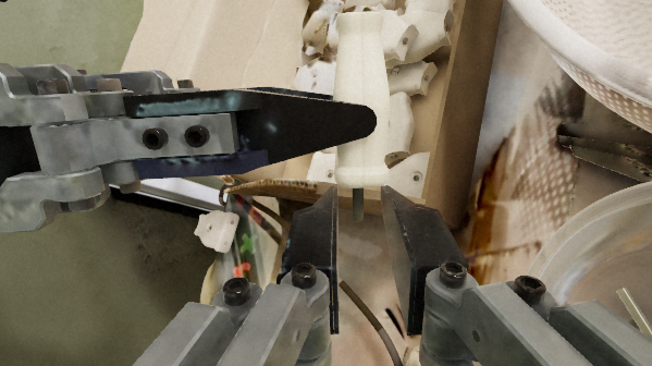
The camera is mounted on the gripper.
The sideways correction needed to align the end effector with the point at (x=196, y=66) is eleven centimetres to the left.
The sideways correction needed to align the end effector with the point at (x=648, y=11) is fifteen centimetres to the right.
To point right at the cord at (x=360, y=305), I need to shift one centimetre to the right and ten centimetres down.
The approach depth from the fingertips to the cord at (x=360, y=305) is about five centimetres.
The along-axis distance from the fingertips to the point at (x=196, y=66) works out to thirteen centimetres.
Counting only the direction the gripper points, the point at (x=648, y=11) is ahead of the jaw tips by eight centimetres.
